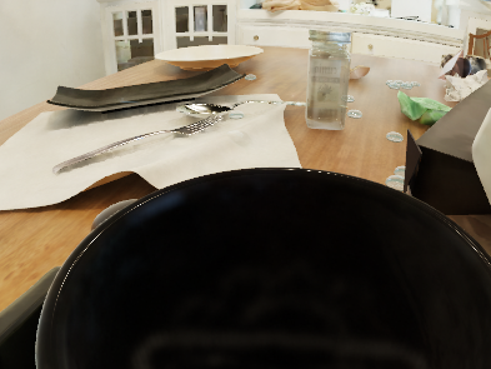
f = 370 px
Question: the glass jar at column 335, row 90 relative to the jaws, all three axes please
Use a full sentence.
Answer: The TCP reaches the glass jar at column 335, row 90 after a tool-frame translation of 7.6 cm to the right, 7.8 cm up and 29.7 cm forward.

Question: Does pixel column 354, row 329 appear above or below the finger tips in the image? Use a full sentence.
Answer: Pixel column 354, row 329 appears below the finger tips in the image.

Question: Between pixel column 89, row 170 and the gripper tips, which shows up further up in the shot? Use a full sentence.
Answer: In the shot, pixel column 89, row 170 appears further up.

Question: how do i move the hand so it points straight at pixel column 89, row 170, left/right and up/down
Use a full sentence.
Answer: For the TCP to aim directly at pixel column 89, row 170, the required in-plane correction is 15.3 cm to the left and 0.5 cm up.

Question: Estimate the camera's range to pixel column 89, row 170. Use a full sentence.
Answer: From the viewpoint of this photo, pixel column 89, row 170 is 30.7 cm away.

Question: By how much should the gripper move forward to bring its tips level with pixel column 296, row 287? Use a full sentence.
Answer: The axial distance from the jaws to pixel column 296, row 287 is 1.4 cm.

